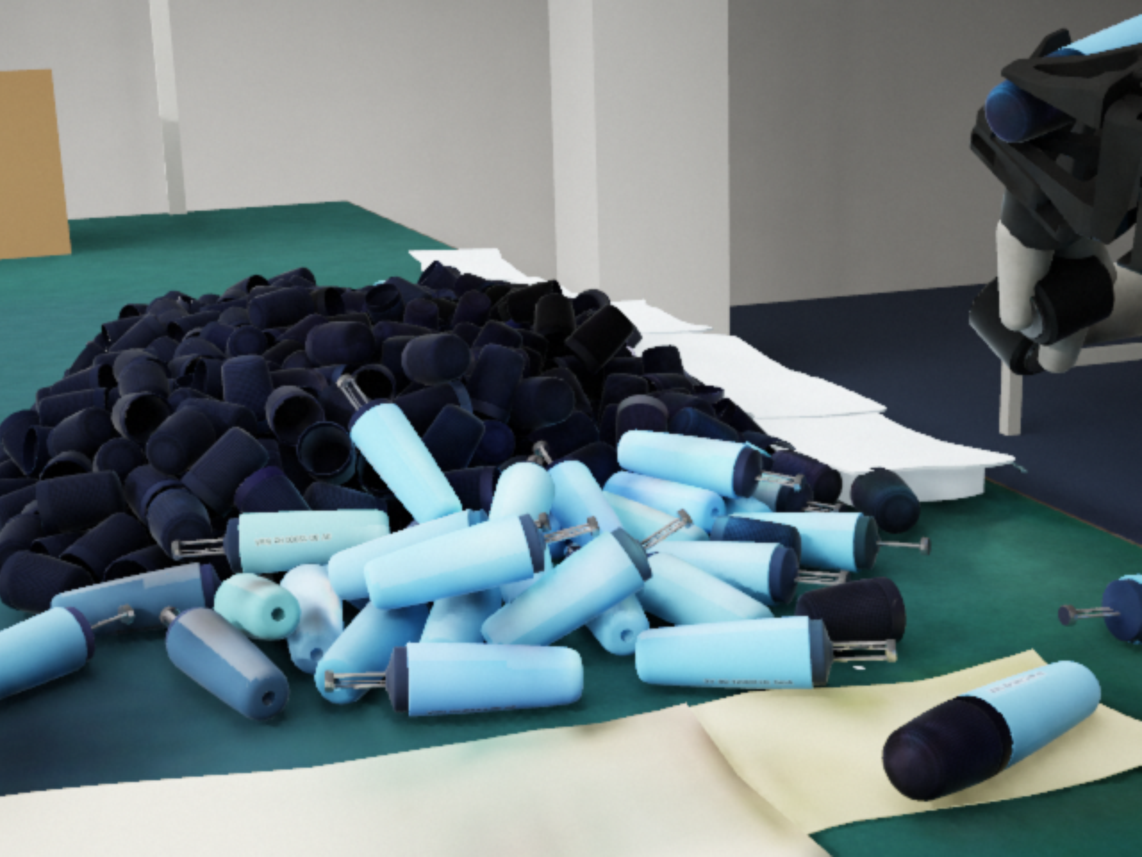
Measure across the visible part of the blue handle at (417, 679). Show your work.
Physical span ≈ 12.7 cm
Edges: (324, 679), (583, 679)
Span in the image = 583 - 324 = 259 px
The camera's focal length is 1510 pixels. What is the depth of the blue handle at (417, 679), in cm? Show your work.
Distance = focal length × physical span / span in the image = 1510 × 12.7 / 259 = 74.0 cm
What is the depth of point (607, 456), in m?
1.03
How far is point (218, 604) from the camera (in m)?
0.85
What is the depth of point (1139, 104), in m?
0.69
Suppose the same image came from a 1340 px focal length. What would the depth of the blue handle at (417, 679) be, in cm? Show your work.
Distance = focal length × physical span / span in the image = 1340 × 12.7 / 259 = 65.7 cm
